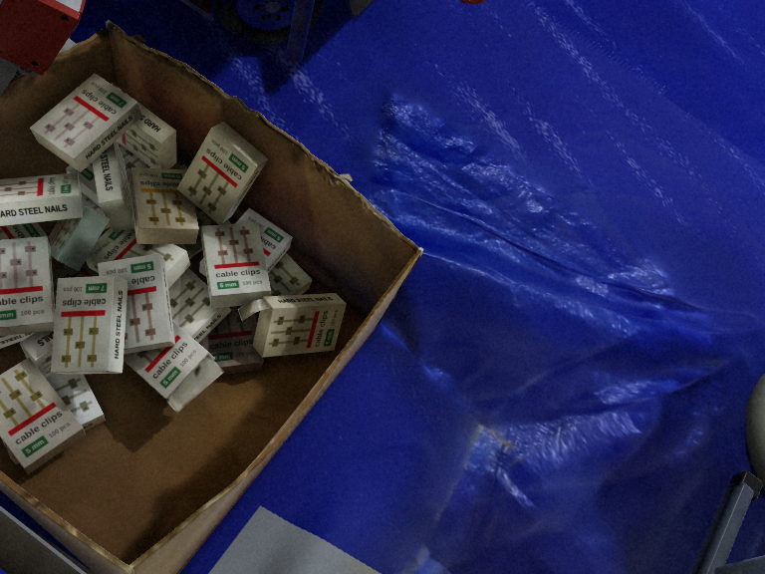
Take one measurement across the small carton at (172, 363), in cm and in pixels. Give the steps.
Physical size ≈ 6.2 cm
Edge pixels: (151, 385), (196, 340)
Apparent size = √((196 − 151)² + (385 − 340)²) = 64 px
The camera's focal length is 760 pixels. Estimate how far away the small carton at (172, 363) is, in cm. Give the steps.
Distance = focal length × physical size / apparent size = 760 × 6.2 / 64 = 73.6 cm
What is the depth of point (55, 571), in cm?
72.6
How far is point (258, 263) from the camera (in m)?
0.823
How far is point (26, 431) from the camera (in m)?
0.723
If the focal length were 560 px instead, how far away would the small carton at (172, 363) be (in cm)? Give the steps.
Distance = focal length × physical size / apparent size = 560 × 6.2 / 64 = 54.2 cm
